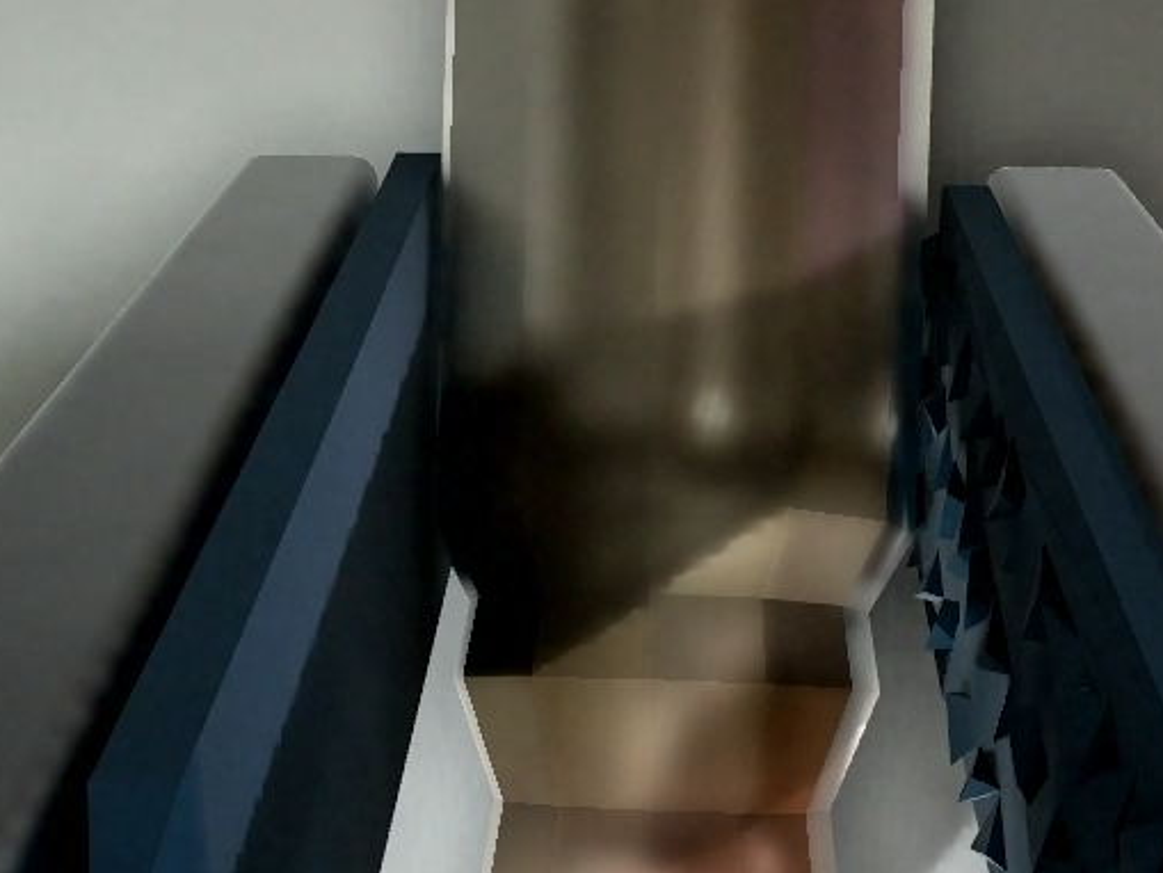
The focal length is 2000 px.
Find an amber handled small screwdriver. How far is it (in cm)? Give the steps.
Position in the image: (677, 862)
Edge pixels: (445, 553), (895, 568)
Apparent size = √((895 − 445)² + (568 − 553)²) = 450 px
True size ≈ 1.9 cm
Depth = focal length × true size / apparent size = 2000 × 1.9 / 450 = 8.4 cm
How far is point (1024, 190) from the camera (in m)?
0.086
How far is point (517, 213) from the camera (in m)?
0.083
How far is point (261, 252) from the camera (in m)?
0.077
